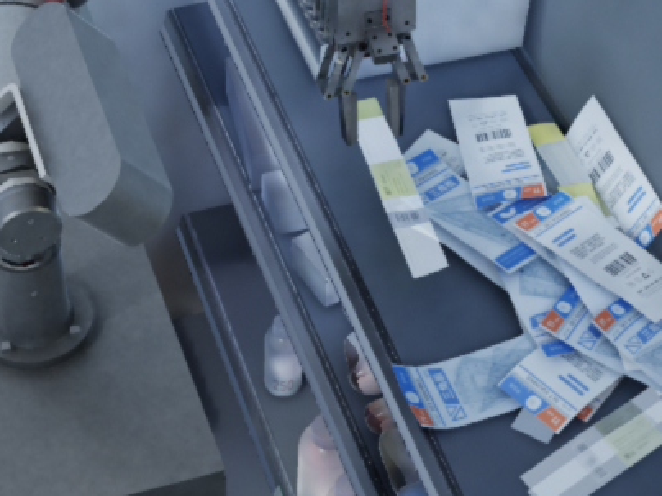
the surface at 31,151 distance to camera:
0.91 metres
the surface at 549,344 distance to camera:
1.68 metres
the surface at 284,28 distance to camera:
2.02 metres
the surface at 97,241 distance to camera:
1.08 metres
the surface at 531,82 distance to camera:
1.98 metres
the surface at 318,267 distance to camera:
2.00 metres
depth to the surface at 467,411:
1.65 metres
